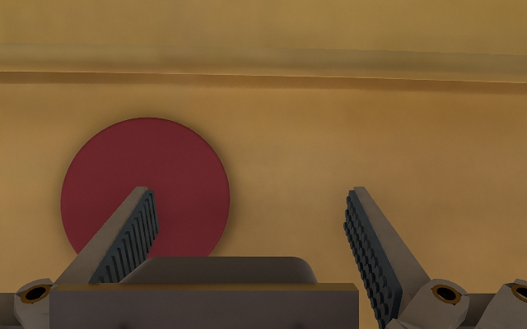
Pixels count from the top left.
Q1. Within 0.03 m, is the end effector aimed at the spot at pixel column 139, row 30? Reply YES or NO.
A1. NO

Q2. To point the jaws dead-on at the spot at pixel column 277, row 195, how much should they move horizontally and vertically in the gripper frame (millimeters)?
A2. It's 13 mm to the right and 19 mm down.

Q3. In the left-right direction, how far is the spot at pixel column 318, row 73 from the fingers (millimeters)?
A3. 29 mm to the right or so.

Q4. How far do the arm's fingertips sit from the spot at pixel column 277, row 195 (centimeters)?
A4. 4.0 cm from the fingertips.

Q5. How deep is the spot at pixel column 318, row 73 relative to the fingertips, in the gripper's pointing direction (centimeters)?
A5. Around 2.1 cm to go.

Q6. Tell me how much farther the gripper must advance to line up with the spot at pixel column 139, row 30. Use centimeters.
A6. That'd be 1.6 cm.

